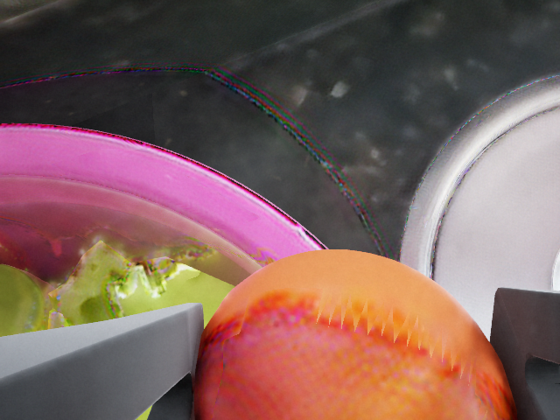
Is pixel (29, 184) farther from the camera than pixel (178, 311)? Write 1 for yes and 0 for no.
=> 1
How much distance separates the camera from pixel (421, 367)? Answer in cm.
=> 8.0 centimetres
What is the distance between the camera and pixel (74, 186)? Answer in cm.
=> 20.0 centimetres
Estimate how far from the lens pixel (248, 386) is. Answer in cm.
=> 8.1 centimetres
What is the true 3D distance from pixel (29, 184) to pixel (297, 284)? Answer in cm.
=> 14.6 centimetres
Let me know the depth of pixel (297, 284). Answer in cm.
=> 9.0 centimetres
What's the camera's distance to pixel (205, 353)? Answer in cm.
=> 9.1 centimetres
